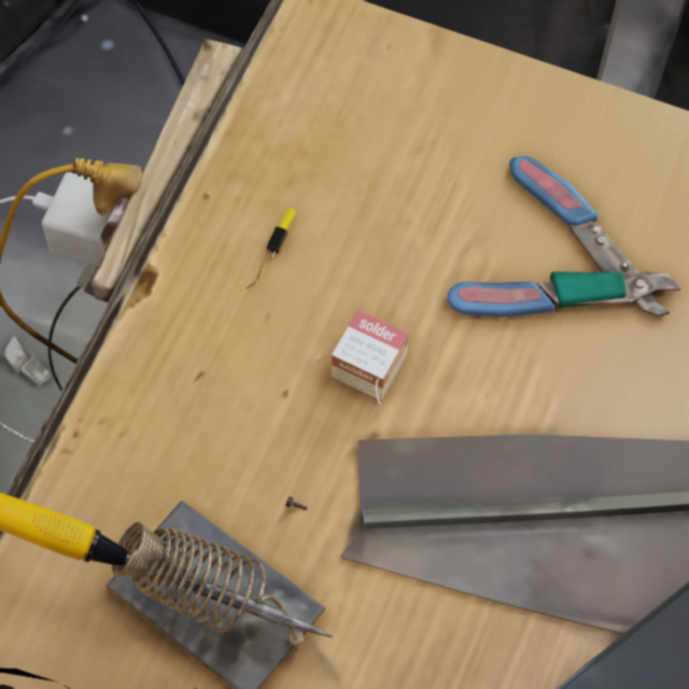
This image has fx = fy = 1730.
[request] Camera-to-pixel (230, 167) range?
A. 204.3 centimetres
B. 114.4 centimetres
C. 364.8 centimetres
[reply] B
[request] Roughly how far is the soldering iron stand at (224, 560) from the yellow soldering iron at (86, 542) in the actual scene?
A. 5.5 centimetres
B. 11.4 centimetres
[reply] B
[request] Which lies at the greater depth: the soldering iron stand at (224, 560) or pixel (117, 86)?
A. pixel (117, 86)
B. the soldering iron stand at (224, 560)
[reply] A
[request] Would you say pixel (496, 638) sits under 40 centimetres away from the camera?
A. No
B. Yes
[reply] A
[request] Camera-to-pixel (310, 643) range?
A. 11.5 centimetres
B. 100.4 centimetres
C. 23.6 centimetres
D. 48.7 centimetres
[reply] B
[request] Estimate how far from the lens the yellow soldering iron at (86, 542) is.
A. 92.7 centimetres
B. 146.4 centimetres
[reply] A
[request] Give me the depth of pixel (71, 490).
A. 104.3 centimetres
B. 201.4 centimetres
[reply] A
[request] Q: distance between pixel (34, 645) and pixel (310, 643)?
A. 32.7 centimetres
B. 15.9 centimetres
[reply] B
